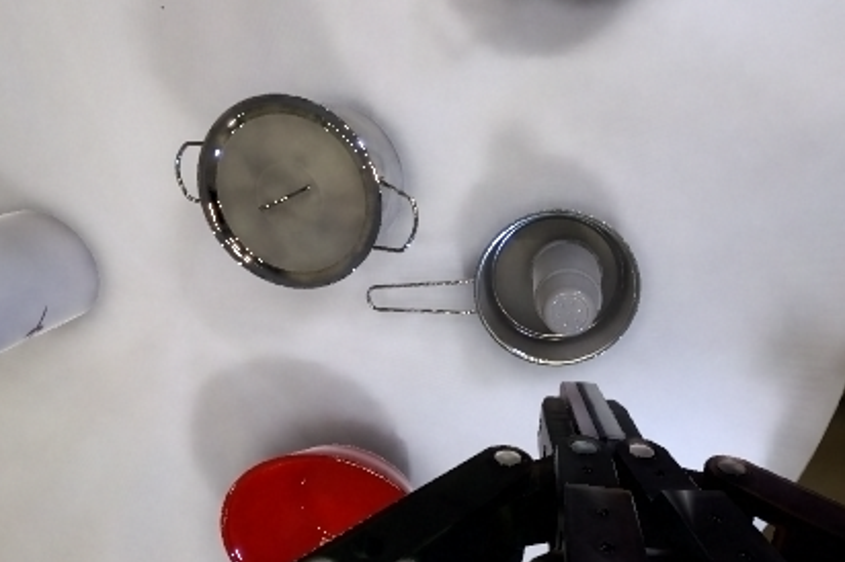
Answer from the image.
Of the grey shaker seen at (571, 286) and the silver small pan seen at (511, 288), the lower depth value goes to the grey shaker.
A grasp on the grey shaker seen at (571, 286) requires a jaw opening of about 3.6 centimetres.
